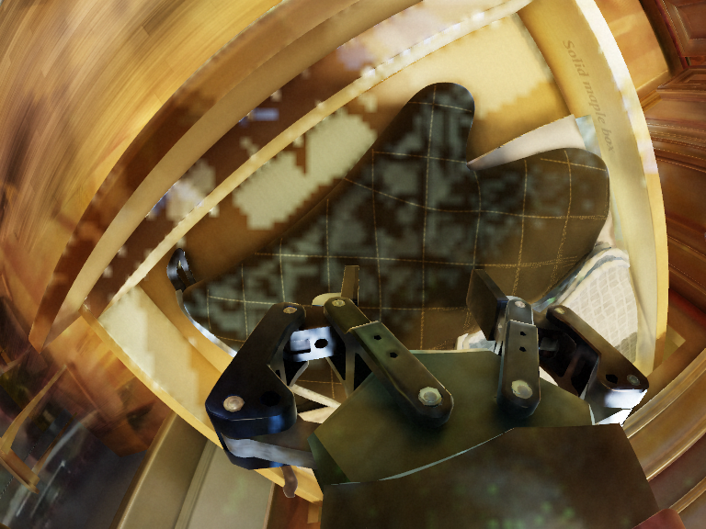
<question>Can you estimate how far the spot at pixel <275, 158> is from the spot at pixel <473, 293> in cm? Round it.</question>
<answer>16</answer>
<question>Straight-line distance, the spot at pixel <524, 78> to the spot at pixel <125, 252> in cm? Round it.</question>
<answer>31</answer>
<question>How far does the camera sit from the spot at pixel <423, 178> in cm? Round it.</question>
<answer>19</answer>
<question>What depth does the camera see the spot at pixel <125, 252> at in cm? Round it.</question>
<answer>17</answer>
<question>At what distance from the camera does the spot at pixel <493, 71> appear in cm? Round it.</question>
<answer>18</answer>
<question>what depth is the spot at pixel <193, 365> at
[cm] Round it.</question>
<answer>27</answer>
